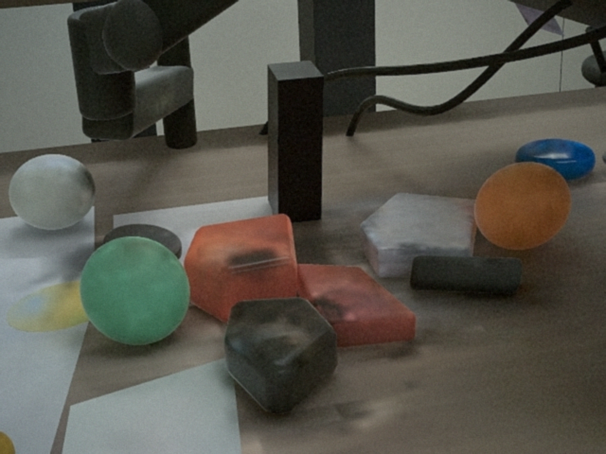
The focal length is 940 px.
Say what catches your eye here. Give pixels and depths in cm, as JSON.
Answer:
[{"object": "orange rounded disc", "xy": [512, 191], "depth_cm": 68.3}, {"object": "black carton", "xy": [295, 119], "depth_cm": 76.8}, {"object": "whitish-grey ellipsoid", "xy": [62, 183], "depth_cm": 77.0}, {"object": "black toy", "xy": [268, 342], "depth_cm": 55.0}, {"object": "green ball", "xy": [143, 282], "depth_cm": 58.7}, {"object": "black bar", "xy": [489, 277], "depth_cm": 65.3}]

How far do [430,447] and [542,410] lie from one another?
0.074 metres

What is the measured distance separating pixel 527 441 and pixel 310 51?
5.500 ft

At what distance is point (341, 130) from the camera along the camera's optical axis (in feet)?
3.357

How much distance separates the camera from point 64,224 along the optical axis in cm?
78.6

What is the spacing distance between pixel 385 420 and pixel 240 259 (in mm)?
168

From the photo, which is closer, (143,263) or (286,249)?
(143,263)

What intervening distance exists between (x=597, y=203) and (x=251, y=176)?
31.8cm

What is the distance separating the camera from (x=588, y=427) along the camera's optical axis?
520 mm

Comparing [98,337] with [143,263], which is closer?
[143,263]

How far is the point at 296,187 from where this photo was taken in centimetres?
78.7

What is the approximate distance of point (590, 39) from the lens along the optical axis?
71.3 centimetres

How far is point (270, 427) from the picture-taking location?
53.2 centimetres

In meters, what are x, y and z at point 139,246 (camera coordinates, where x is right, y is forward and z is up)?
(-0.104, 0.601, -0.012)

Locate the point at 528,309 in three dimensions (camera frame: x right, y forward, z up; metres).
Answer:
(0.154, 0.644, -0.057)

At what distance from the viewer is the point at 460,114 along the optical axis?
41.72 inches

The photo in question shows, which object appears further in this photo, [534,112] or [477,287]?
[534,112]

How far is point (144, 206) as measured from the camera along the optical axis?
0.845 m
